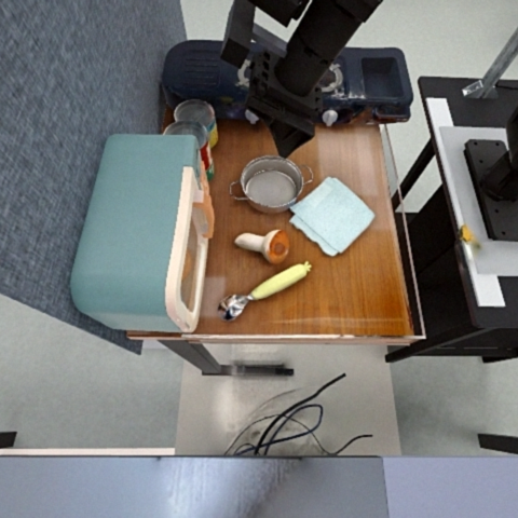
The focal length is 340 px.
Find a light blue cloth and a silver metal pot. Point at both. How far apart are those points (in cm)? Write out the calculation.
Light blue cloth: at (340, 214), depth ~ 54.3 cm
Silver metal pot: at (282, 179), depth ~ 57.6 cm
Difference across the image ~ 11.3 cm
Depth difference = 57.6 - 54.3 = 3.3 cm
Straight-line distance = sqrt(difference across the image**2 + depth difference**2) = sqrt(11.3**2 + 3.3**2) = 11.8 cm
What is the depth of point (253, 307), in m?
0.49
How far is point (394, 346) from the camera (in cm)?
115.0
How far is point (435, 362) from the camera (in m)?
1.14
